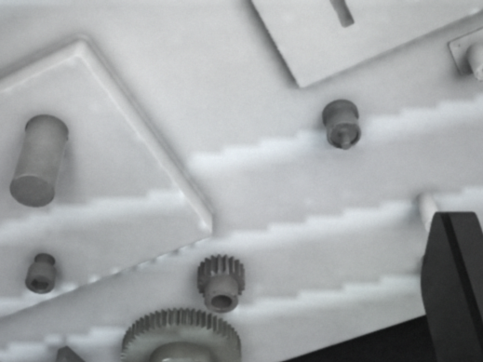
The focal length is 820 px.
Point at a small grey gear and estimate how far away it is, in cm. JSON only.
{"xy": [222, 295], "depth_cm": 39.2}
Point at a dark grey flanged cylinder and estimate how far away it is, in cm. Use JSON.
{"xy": [335, 124], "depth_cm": 32.3}
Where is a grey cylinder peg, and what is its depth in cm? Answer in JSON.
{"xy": [46, 140], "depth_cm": 30.9}
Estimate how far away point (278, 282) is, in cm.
40.4
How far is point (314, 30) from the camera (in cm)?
30.3
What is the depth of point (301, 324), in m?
0.425
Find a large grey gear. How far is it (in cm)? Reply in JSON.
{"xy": [197, 348], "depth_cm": 41.7}
